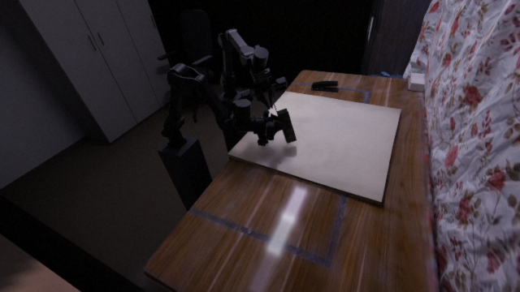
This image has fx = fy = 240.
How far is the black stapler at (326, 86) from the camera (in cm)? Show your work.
Real span: about 14.0 cm
Opposite edges: (311, 86), (336, 86)
Span in pixels = 336 - 311 = 25 px
Distance = focal length * real span / span in pixels = 240 * 14.0 / 25 = 134.4 cm
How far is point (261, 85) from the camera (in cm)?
92.3
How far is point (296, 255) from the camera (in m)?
0.671
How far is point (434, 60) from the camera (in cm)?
100.1
